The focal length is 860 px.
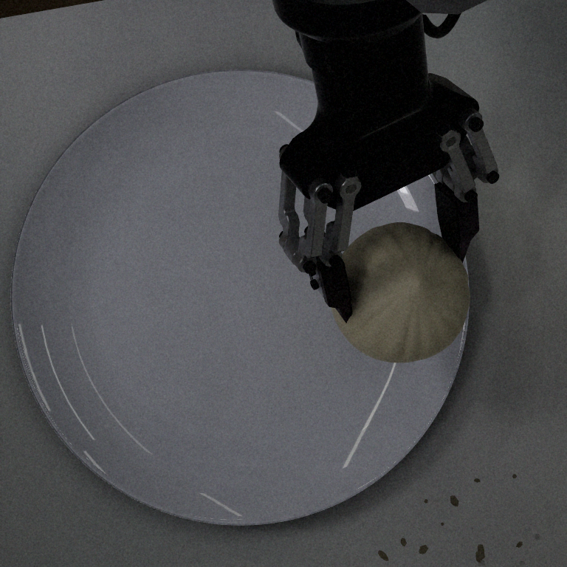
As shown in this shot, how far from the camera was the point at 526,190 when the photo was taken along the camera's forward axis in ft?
2.092

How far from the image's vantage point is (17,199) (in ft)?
1.984

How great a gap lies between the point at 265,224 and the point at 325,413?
0.139m

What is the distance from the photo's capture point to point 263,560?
0.589 m

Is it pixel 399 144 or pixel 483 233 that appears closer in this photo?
pixel 399 144

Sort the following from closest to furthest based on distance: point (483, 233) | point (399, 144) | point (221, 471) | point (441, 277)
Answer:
1. point (399, 144)
2. point (441, 277)
3. point (221, 471)
4. point (483, 233)

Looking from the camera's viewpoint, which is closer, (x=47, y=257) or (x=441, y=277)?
(x=441, y=277)

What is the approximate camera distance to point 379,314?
45.1 centimetres

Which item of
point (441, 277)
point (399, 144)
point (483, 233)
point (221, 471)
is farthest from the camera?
point (483, 233)

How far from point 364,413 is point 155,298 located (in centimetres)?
16.5

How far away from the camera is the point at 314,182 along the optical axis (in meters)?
0.381

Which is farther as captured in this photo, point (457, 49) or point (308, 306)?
point (457, 49)

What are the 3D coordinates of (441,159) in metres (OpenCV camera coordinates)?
(0.075, -0.059, 0.409)

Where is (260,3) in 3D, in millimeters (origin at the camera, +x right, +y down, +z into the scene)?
(-17, -207, 638)

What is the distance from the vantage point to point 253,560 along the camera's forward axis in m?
0.588

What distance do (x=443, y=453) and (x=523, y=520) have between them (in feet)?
0.240

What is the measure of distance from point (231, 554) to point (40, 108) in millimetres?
339

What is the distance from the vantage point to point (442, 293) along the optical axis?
0.452 meters

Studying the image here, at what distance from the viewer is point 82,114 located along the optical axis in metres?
0.616

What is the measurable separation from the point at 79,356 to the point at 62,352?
1.2cm

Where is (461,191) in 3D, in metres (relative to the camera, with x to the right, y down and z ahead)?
(0.089, -0.046, 0.431)

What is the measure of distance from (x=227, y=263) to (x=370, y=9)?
0.309m

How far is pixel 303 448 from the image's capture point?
59.1cm
